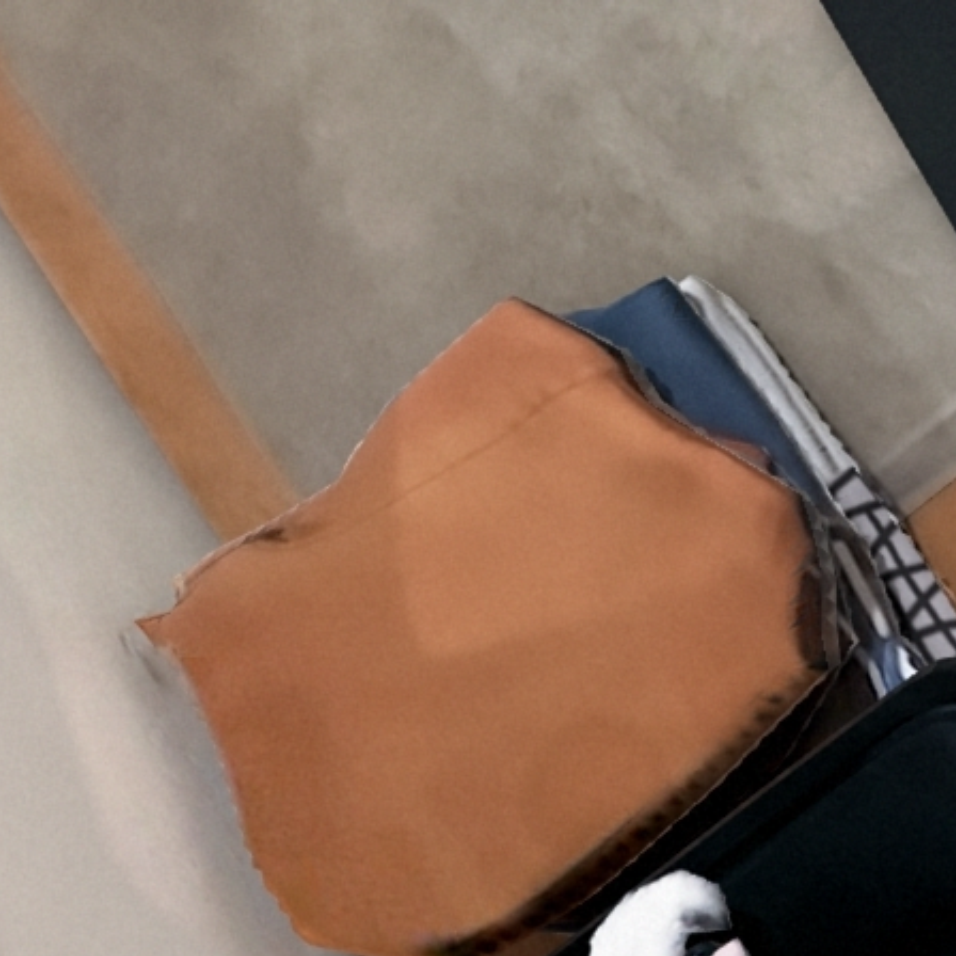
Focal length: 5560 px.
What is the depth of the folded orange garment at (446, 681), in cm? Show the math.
Real size ≈ 20.7 cm
Opposite edges: (247, 852), (725, 445)
Size in the image = √((725 − 247)² + (852 − 445)²) = 628 px
Depth = focal length × real size ÷ size in the image = 5560 × 20.7 ÷ 628 = 183.3 cm
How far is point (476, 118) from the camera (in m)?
1.957
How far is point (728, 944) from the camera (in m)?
1.739
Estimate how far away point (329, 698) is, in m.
1.850
